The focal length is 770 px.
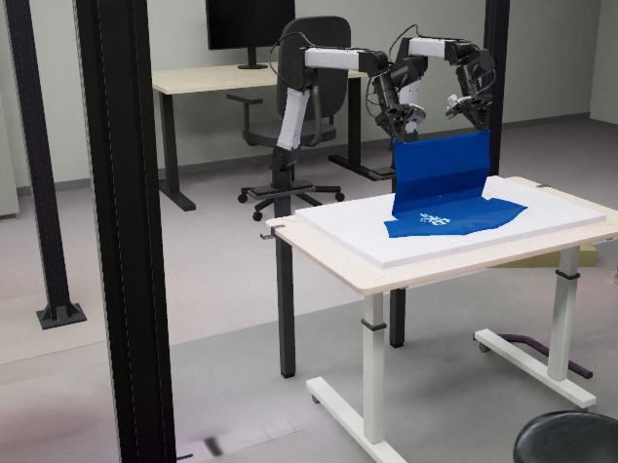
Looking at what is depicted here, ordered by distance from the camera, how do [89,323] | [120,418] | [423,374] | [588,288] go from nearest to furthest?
1. [120,418]
2. [423,374]
3. [89,323]
4. [588,288]

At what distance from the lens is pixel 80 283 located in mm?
3588

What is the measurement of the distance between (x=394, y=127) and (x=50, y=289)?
1.696 meters

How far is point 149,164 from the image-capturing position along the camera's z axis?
105.1 centimetres

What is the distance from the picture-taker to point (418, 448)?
2.327 metres

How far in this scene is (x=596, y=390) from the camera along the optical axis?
2.611 m

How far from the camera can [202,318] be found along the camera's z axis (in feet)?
10.540

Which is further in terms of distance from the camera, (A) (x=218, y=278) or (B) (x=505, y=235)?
(A) (x=218, y=278)

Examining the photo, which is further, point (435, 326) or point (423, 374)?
point (435, 326)

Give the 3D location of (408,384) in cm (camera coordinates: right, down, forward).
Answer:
(34.9, 53.5, 267.8)

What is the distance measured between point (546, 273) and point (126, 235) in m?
2.871

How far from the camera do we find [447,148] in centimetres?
226.7

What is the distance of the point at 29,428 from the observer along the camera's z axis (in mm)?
2486

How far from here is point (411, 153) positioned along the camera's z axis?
7.272ft

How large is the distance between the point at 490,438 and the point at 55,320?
182.5 cm

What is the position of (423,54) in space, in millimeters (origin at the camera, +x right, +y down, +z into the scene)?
(366, -566, 2446)

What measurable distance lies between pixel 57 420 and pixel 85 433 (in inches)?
5.29
